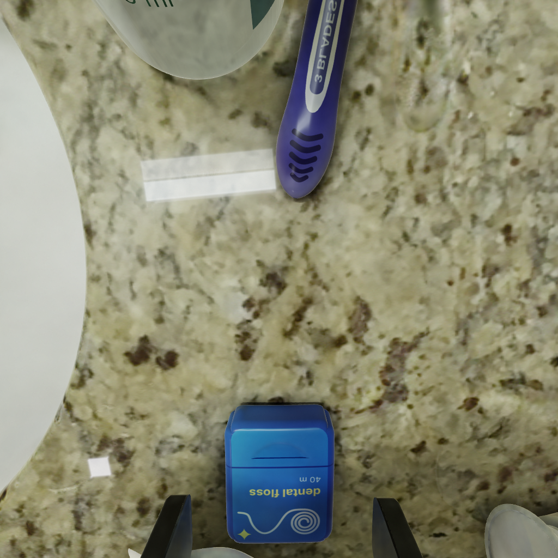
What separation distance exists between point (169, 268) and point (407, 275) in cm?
9.1

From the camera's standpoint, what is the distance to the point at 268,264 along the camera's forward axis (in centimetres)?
10.4

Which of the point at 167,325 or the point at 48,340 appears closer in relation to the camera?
the point at 167,325

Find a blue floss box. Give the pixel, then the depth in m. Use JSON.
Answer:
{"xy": [296, 486], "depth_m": 0.100}

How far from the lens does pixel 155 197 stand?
10.0 centimetres

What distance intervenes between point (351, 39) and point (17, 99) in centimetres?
29.1

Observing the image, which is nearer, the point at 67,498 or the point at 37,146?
the point at 67,498

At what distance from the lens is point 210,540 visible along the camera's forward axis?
4.80 inches

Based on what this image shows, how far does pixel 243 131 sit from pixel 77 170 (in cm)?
6.2

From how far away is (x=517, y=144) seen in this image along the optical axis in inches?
3.85

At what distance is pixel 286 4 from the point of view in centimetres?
9.1

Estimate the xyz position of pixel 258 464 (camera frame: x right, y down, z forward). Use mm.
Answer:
(-8, 67, 99)

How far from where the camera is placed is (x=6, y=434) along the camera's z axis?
20.0 centimetres

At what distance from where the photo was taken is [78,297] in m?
0.224

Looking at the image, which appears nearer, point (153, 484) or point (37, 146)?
point (153, 484)

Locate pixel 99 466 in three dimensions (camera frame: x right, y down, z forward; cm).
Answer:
(-7.6, 8.0, 11.6)

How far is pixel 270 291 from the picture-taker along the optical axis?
0.105 meters

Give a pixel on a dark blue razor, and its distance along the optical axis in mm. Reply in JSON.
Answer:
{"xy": [310, 101], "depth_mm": 82}
